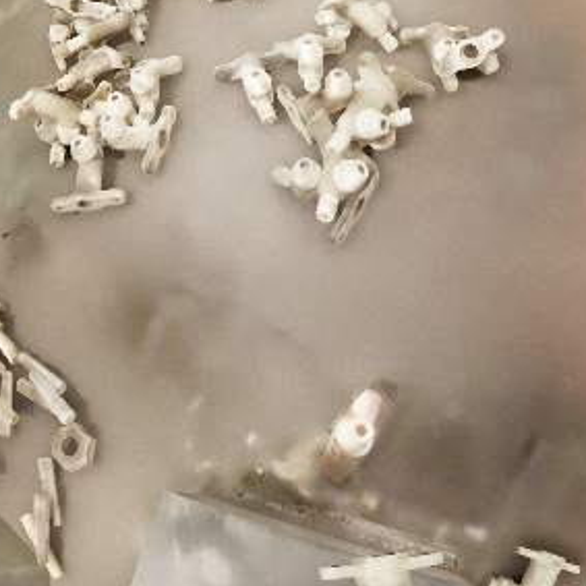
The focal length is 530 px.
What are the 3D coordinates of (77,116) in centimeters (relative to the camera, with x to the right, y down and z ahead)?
(-13.0, -10.1, 28.8)

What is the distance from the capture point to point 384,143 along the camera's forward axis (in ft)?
0.91

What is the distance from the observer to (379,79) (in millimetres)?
255

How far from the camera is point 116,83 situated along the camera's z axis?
0.32 metres

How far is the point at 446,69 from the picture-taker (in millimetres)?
287

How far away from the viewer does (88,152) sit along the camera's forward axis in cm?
28.1

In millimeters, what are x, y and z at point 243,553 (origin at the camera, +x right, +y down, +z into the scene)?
(-20, 96, 181)

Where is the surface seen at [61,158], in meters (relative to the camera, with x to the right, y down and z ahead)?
(-0.147, -0.081, 0.306)

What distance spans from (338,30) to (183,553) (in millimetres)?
304

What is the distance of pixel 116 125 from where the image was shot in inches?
11.42

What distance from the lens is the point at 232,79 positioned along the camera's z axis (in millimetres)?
320

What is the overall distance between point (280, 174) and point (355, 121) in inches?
2.04

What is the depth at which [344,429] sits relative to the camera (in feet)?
0.71

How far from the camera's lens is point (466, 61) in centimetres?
28.1
